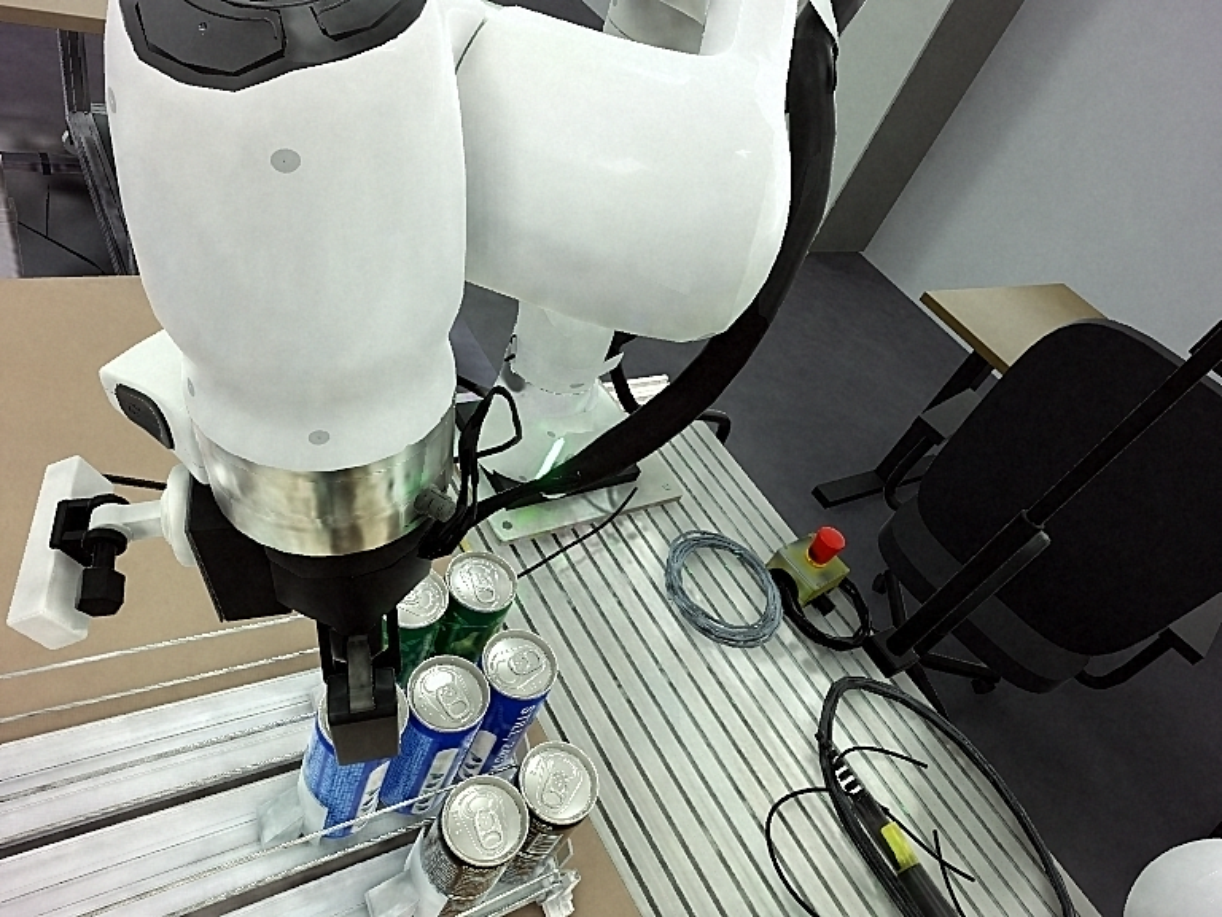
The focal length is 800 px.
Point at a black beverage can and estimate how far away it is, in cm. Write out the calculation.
Pixel: (489, 823)
Edge pixels: (440, 891), (509, 782)
Size in pixels = √((509 - 440)² + (891 - 782)²) = 129 px
Real size ≈ 7.5 cm
Depth = focal length · real size / size in pixels = 800 · 7.5 / 129 = 46.5 cm
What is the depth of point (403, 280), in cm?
21.1
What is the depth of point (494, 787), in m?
0.487
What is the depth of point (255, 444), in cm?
24.0
